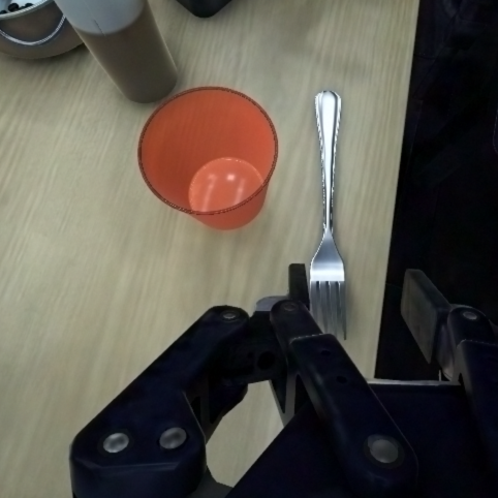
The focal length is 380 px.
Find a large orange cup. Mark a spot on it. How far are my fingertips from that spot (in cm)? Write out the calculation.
Where the fingertips would meet: at (352, 284), depth ≈ 16.8 cm
Large orange cup: at (212, 159), depth ≈ 28.7 cm
Ahead = object depth − fingertip depth = 28.7 − 16.8 = 11.9 cm
Right of the fingertips ≈ -8.7 cm
Down from the fingertips ≈ -6.9 cm
Total distance = √(ahead² + right² + down²) = √(11.9² + (-8.7)² + (-6.9)²) = 16.3 cm
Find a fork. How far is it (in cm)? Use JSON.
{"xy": [327, 117], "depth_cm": 29.9}
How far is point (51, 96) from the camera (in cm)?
29.8
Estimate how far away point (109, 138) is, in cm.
29.0
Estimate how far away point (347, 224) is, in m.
0.278
